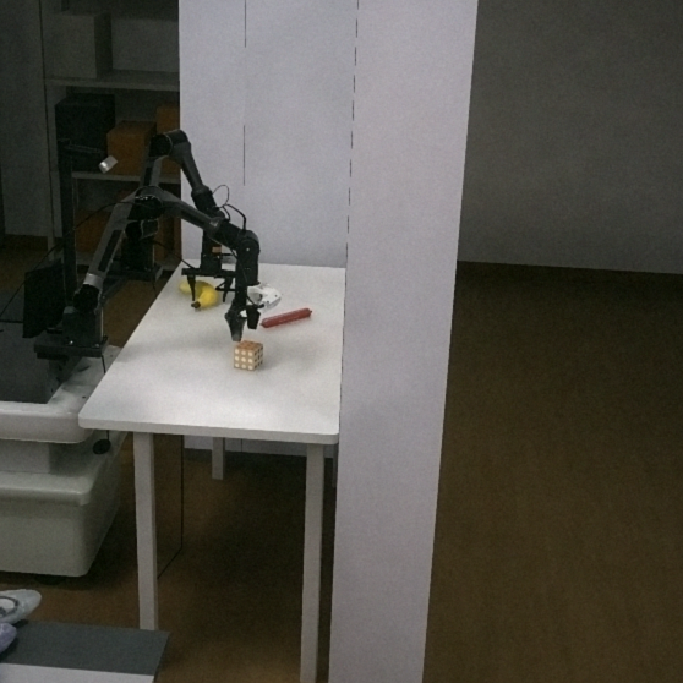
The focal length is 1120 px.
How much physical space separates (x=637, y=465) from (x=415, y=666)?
2.071 m

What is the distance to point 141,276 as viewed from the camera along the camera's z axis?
3.315 metres

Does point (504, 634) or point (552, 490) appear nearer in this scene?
point (504, 634)

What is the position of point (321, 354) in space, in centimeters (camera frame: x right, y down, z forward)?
(-5.3, 3.4, 293.3)

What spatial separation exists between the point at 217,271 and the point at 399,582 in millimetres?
1304

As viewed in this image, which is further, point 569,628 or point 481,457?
point 481,457

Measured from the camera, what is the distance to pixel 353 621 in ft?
7.995

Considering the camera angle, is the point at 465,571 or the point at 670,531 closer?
the point at 465,571

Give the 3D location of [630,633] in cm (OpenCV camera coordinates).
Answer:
(80.1, 80.8, 310.7)

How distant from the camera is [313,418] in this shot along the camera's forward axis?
257.7 cm

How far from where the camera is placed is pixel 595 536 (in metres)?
3.574

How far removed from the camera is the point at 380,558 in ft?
7.455

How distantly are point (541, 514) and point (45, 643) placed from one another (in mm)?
1820

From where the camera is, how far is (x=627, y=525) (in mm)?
3645

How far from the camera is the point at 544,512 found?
370.5 cm

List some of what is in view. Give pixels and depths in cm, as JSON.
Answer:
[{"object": "patterned cube", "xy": [242, 360], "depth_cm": 280.9}]

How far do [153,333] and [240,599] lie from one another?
0.801 metres

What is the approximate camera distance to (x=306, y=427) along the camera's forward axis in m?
2.528
